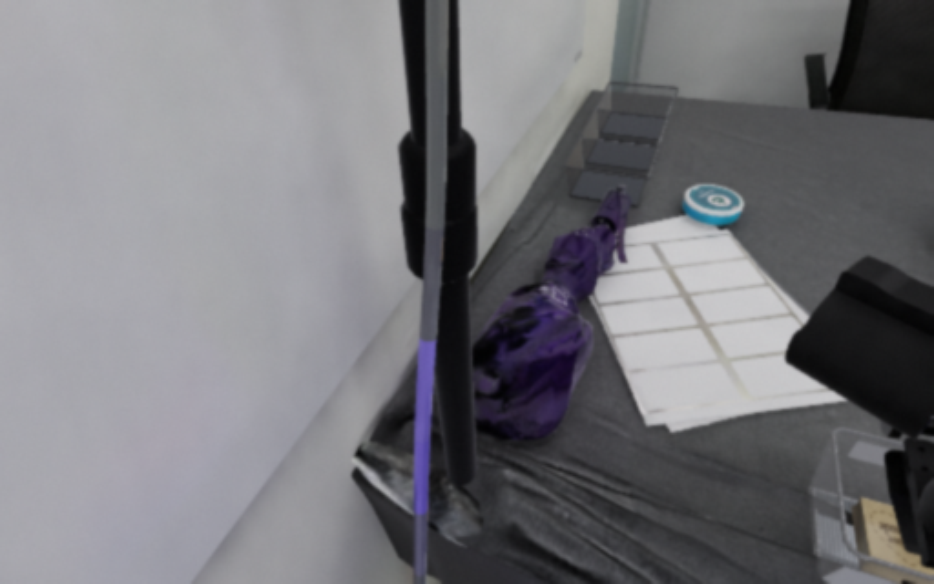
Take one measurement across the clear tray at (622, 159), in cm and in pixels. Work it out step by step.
True size ≈ 12.8 cm
Edges: (583, 129), (658, 152)
Size in the image = √((658 - 583)² + (152 - 129)²) = 78 px
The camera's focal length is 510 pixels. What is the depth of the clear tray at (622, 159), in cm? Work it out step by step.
Depth = focal length × true size / size in the image = 510 × 12.8 / 78 = 83.7 cm
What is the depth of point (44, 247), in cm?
18.3
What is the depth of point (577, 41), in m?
0.786
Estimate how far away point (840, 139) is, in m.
0.858
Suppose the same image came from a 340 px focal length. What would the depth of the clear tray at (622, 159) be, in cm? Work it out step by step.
Depth = focal length × true size / size in the image = 340 × 12.8 / 78 = 55.8 cm
